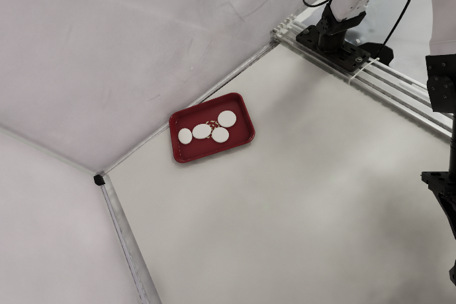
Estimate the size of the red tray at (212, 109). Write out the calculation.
Real size ≈ 23.8 cm
Edges: (171, 140), (248, 114)
Apparent size = √((248 − 171)² + (140 − 114)²) = 81 px
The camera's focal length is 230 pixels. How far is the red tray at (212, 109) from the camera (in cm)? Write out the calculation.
Distance = focal length × real size ÷ apparent size = 230 × 23.8 ÷ 81 = 67.6 cm
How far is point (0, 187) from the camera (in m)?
0.399
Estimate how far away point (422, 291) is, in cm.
39.9
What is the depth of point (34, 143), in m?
0.546
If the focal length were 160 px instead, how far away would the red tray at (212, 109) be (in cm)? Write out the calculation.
Distance = focal length × real size ÷ apparent size = 160 × 23.8 ÷ 81 = 47.0 cm
